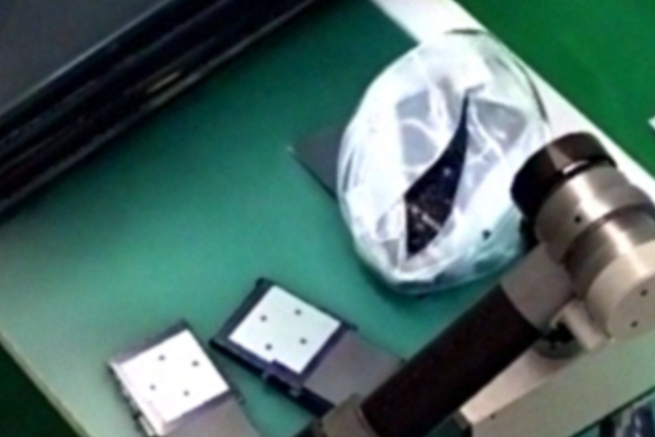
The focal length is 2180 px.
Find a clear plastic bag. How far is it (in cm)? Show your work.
Pixel: (453, 108)
Opposite edges: (401, 291), (481, 29)
Size in pixels = √((481 − 401)² + (291 − 29)²) = 274 px
Actual size ≈ 18.3 cm
Depth = focal length × actual size / size in pixels = 2180 × 18.3 / 274 = 145.6 cm
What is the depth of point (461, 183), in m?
1.432
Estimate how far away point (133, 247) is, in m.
1.491
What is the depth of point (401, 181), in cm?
144.6
